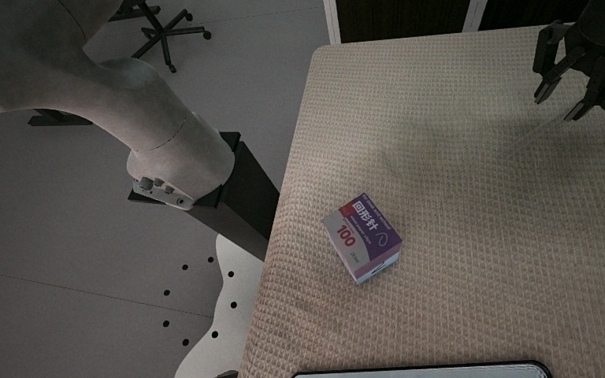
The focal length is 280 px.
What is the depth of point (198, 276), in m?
1.261
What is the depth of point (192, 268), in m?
1.287
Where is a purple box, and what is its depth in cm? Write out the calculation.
Pixel: (347, 230)
Opposite edges: (344, 205), (381, 263)
Span in pixels = sqrt((381 - 344)^2 + (263 - 205)^2) = 69 px
Actual span: about 8.1 cm
Depth = focal length * actual span / span in pixels = 280 * 8.1 / 69 = 32.9 cm
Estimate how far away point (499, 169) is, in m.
0.438
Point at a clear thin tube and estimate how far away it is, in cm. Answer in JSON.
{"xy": [510, 149], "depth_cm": 43.4}
